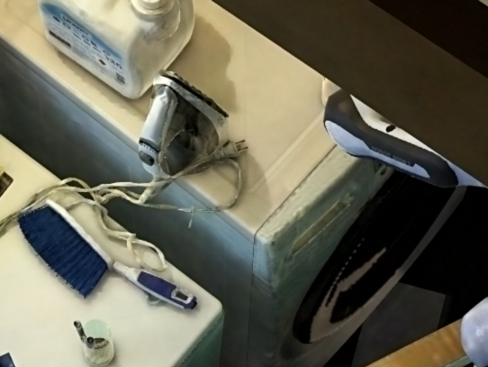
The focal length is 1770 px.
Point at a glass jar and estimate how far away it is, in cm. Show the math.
Position in the image: (103, 339)
Edge pixels: (82, 345), (111, 335)
Span in pixels = sqrt((111 - 82)**2 + (345 - 335)**2) = 31 px
Actual span ~ 4.7 cm
Depth = focal length * actual span / span in pixels = 1770 * 4.7 / 31 = 268.4 cm
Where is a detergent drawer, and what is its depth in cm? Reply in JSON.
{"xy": [320, 201], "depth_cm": 276.8}
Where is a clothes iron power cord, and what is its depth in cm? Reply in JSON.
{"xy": [239, 189], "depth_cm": 275.4}
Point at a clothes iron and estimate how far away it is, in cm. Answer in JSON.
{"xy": [191, 120], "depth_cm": 263.1}
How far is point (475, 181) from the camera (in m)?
2.221
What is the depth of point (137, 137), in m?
2.802
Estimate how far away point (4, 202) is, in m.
2.843
